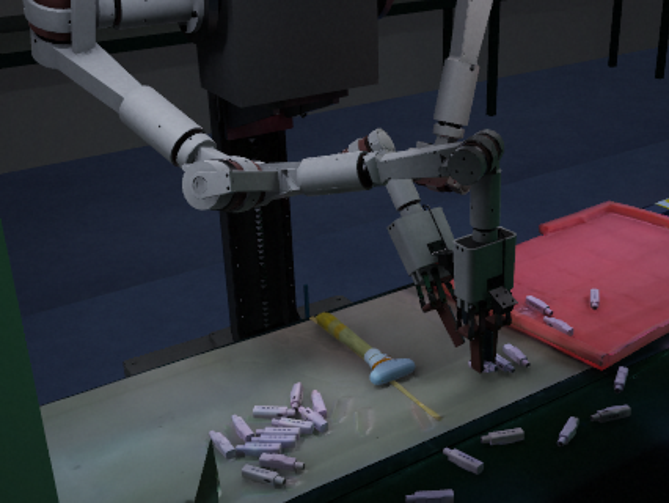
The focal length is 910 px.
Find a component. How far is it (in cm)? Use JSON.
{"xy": [611, 412], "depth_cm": 122.5}
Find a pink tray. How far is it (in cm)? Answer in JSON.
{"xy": [649, 290], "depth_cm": 153.8}
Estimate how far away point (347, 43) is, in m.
1.56
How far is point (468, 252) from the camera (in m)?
1.21
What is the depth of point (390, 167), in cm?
119.7
